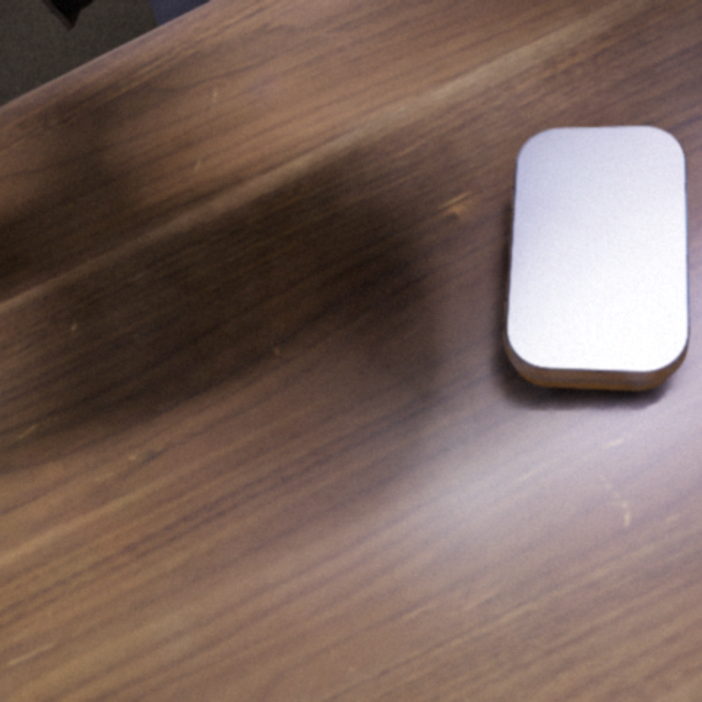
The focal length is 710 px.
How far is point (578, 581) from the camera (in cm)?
23.4
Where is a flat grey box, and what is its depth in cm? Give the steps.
Pixel: (606, 265)
Endpoints: (596, 127), (596, 388)
Apparent size = 388 - 127 = 261 px
Actual size ≈ 9.7 cm
Distance from the camera = focal length × actual size / apparent size = 710 × 9.7 / 261 = 26.4 cm
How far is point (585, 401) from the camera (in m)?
0.252
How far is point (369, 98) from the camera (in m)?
0.311
